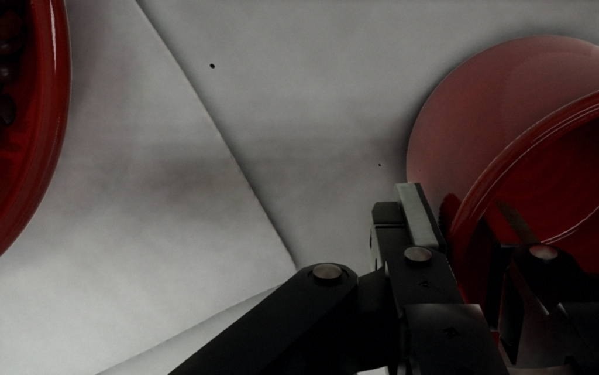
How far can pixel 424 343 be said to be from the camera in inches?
3.66

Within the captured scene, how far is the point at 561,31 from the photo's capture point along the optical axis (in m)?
0.20

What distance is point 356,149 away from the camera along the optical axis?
0.21 metres

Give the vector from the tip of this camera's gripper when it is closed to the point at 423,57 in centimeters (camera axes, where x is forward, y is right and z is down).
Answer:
(3.2, 0.4, -4.9)

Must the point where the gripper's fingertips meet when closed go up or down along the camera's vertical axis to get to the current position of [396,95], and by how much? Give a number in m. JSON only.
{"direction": "up", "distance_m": 0.038}

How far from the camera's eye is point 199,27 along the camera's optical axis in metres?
0.20

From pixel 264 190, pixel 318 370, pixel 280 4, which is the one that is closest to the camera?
pixel 318 370

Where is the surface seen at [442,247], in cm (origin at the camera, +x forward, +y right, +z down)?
(13.2, 3.0, 1.2)

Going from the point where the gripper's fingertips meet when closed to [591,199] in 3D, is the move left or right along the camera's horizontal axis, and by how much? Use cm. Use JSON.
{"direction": "right", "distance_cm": 6.5}

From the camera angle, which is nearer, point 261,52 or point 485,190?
point 485,190

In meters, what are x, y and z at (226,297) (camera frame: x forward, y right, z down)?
(0.232, -0.027, 0.040)

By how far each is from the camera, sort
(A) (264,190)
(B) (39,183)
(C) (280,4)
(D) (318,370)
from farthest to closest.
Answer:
(A) (264,190)
(C) (280,4)
(B) (39,183)
(D) (318,370)

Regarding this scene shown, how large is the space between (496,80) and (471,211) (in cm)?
5.2

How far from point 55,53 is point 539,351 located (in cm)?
11.4

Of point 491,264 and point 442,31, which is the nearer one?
point 491,264

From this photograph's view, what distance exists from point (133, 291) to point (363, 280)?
0.418 feet

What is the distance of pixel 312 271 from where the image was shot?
0.12m

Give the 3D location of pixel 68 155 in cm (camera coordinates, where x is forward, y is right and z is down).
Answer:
(20.9, -7.6, -1.0)

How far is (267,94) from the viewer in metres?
0.21

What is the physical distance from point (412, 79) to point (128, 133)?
0.305 ft

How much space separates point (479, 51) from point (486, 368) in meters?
0.14

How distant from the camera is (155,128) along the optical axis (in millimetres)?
205

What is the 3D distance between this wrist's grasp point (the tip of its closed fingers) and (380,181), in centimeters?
5.1

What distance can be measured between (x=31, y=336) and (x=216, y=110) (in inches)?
4.42

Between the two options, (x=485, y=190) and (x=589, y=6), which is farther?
(x=589, y=6)

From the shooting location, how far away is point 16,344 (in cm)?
23.9

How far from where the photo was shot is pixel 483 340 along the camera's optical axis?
0.304 feet
